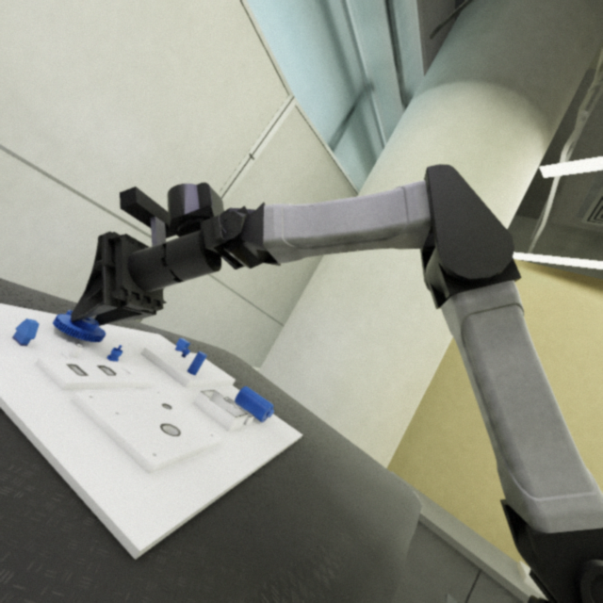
Q1. Estimate the true distance between the point at column 488, row 294 and the large blue cylinder at column 252, row 404.
[A] 74.9 centimeters
[B] 9.0 centimeters
[C] 37.0 centimeters
[D] 18.3 centimeters
A1. C

Q2. what's the gap in depth from the point at column 569, row 469 to the point at column 154, row 307
[A] 8.3 centimeters
[B] 12.5 centimeters
[C] 18.8 centimeters
A2. C

Q3. Report the depth value at the blue peg at column 29, row 334.
[A] 64.8 centimeters
[B] 32.0 centimeters
A3. B

Q4. Relative to the camera, is the point at column 293, row 602 nearer than the large blue cylinder at column 252, row 404?
[A] No
[B] Yes
A4. B

Q5. How far does the point at column 2, row 323 lie from the point of view of this shot?
[A] 63.9 centimeters
[B] 18.3 centimeters
[C] 34.2 centimeters
A5. C

